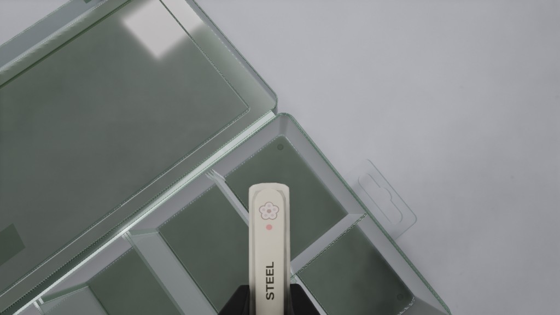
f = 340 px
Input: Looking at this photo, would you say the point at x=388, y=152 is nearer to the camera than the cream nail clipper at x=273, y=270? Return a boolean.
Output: false
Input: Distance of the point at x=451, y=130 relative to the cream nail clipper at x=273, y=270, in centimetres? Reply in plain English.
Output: I'd say 16.3 centimetres.
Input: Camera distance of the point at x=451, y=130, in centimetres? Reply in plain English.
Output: Estimated at 21.3 centimetres.
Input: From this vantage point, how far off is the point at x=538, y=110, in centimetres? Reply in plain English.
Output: The camera is 21.7 centimetres from the point at x=538, y=110.
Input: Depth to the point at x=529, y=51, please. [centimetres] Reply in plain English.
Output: Somewhere near 22.3 centimetres.
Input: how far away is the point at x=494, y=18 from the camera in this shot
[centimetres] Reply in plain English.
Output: Depth: 22.6 centimetres.
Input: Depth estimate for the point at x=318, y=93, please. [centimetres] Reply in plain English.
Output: Around 21.4 centimetres.
